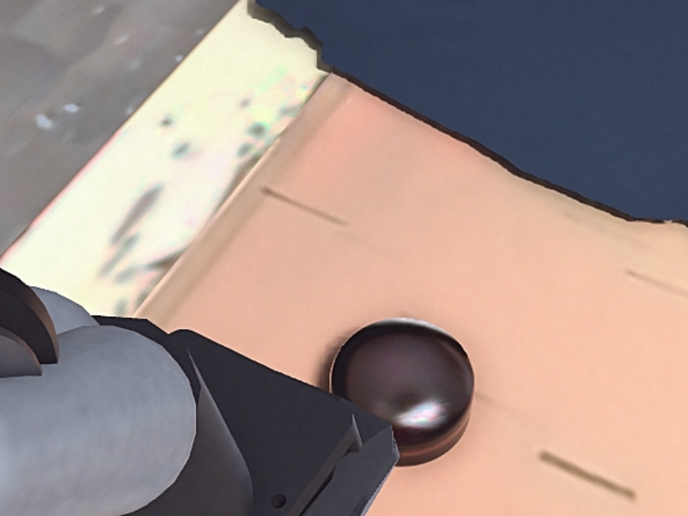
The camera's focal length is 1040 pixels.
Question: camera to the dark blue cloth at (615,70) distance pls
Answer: 481 mm.

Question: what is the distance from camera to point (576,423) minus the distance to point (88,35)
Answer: -1454 mm.

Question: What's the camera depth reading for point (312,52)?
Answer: 514 mm.

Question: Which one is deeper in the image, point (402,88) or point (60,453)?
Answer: Point (402,88).

